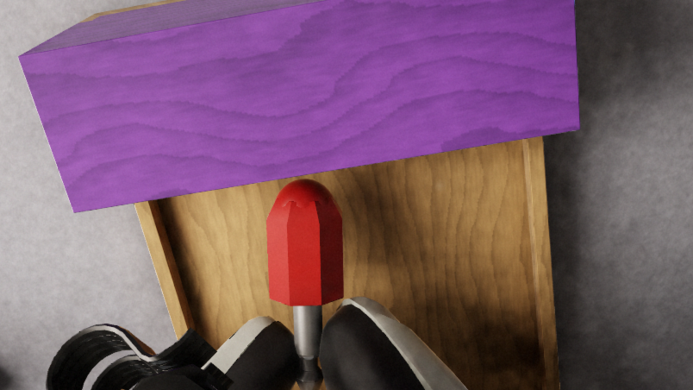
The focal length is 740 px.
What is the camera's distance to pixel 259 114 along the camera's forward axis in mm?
145

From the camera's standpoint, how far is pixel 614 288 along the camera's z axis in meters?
0.217

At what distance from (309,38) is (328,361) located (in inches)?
3.08

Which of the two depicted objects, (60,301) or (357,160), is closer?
(357,160)

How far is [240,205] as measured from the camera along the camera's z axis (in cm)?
19.6

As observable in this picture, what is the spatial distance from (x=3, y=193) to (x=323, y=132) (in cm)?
10.8

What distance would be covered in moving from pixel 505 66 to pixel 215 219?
9.1 cm

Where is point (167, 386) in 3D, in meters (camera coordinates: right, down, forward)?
(-0.027, 0.029, 0.110)

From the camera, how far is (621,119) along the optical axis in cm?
19.7

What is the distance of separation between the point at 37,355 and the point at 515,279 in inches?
5.70

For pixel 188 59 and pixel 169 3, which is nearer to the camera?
pixel 188 59

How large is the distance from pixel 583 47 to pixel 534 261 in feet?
0.185

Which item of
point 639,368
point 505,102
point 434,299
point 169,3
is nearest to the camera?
point 505,102

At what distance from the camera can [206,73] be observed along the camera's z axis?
0.466ft

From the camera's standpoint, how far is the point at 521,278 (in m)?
0.205

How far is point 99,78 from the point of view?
0.142 meters

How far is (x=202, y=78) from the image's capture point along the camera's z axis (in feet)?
0.467

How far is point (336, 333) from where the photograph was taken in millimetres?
177

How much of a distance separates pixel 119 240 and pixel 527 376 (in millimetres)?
125

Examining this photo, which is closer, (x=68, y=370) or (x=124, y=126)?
(x=68, y=370)

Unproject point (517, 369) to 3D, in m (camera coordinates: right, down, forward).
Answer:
(0.050, 0.051, 0.217)

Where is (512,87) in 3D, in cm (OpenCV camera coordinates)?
(3.2, -2.1, 14.3)

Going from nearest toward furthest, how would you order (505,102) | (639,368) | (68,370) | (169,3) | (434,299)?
(68,370)
(505,102)
(169,3)
(434,299)
(639,368)
